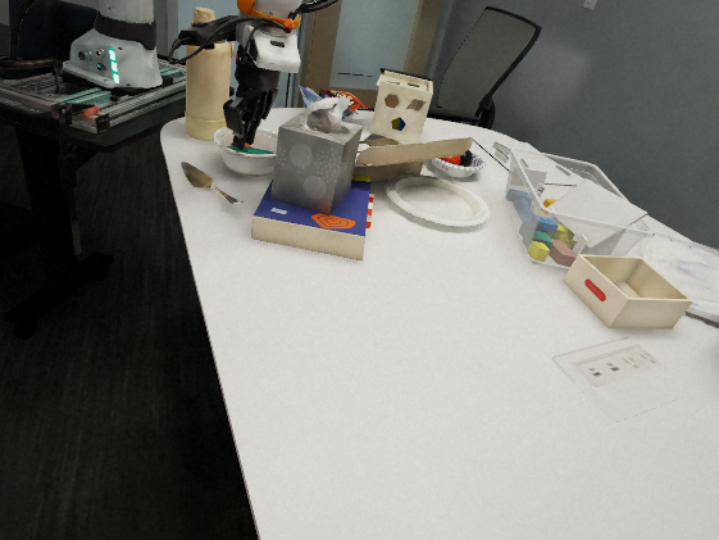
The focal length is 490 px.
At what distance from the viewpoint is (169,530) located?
3.754ft

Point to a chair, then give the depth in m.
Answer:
[497, 33], 2.162 m

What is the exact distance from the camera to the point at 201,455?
1.309 meters

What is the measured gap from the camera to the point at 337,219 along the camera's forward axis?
811 millimetres

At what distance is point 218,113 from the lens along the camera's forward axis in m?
1.055

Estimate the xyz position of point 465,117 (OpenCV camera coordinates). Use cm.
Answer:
(42.6, -61.2, 194.0)

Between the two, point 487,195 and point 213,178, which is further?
point 487,195

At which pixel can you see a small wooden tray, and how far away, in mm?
(635,303), 756 mm

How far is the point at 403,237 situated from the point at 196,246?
36.4cm

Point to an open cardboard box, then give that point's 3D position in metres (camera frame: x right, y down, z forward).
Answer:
(376, 160), at (0.031, -0.201, 0.891)

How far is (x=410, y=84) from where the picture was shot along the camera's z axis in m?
1.361

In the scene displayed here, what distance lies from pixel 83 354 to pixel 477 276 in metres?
1.269

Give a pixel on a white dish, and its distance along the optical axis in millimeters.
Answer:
(472,209), 1049 millimeters

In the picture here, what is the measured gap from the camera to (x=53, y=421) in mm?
1306

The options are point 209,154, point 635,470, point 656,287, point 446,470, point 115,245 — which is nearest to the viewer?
point 446,470

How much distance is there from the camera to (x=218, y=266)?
0.721 m

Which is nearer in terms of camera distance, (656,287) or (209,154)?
(656,287)

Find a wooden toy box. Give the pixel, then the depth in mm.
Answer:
[414, 107], 1407 mm

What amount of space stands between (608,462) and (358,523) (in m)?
0.309

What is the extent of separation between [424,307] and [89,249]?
166.8 centimetres

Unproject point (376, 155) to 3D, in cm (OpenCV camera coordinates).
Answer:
(3.0, -20.8, 88.4)

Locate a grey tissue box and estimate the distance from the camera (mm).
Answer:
(306, 176), 787 mm

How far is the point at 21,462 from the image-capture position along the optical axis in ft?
3.947
